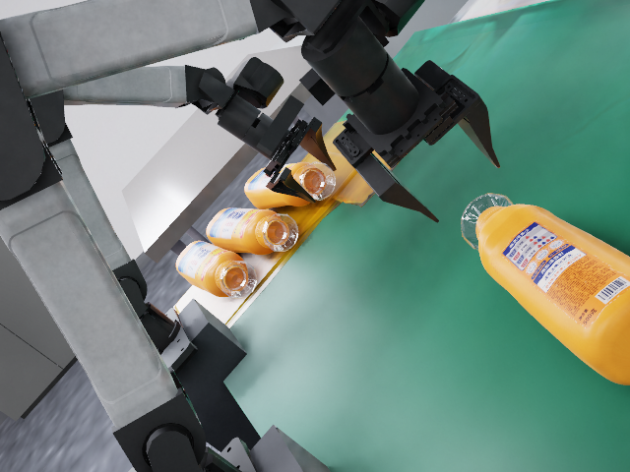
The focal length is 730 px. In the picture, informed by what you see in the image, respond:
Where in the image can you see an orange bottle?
(592,295)

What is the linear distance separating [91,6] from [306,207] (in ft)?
2.714

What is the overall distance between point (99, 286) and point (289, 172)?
1.955 feet

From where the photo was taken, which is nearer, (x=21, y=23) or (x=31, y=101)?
(x=21, y=23)

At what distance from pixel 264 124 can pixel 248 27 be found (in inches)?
23.32

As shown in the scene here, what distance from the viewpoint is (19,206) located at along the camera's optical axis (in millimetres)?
529

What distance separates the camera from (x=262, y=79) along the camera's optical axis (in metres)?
1.162

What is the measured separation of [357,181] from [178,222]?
2.764 feet

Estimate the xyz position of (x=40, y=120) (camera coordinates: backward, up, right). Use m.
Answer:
(-1.001, 0.158, -0.374)

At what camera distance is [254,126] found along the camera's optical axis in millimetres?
1160

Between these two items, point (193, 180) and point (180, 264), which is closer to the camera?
point (180, 264)

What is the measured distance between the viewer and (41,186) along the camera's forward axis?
0.532 metres

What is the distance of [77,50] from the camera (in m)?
0.532

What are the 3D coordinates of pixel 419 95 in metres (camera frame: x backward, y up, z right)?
(-0.663, 0.127, 0.095)

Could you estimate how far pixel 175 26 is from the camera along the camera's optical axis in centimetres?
55.3

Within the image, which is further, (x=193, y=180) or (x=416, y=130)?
(x=193, y=180)

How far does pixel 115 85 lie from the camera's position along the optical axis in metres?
1.065

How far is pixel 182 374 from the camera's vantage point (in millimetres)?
1073
